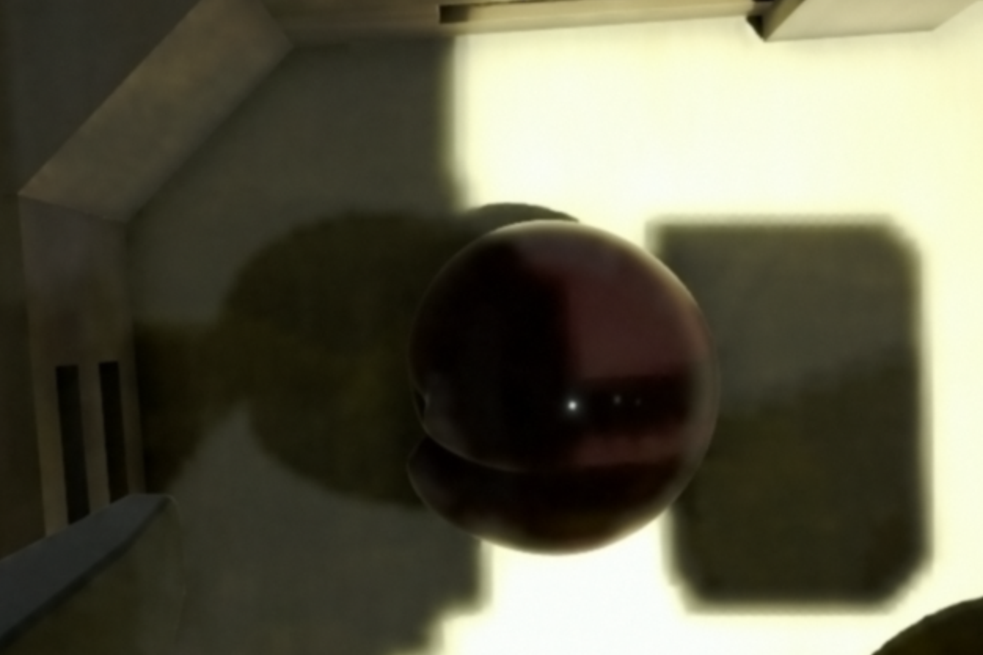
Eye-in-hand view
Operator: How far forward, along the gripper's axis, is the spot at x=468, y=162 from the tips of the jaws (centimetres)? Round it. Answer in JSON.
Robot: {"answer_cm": 11}
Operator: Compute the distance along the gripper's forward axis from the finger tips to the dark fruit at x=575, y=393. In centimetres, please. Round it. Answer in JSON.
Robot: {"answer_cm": 5}
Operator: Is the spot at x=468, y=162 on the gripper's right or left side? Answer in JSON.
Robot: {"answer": "left"}
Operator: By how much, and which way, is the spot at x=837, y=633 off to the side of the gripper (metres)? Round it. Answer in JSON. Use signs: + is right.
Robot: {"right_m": 0.05}
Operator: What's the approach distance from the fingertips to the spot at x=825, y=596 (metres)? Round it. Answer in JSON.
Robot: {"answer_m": 0.09}
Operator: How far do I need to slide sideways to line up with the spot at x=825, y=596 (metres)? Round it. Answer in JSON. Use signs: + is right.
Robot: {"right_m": 0.05}
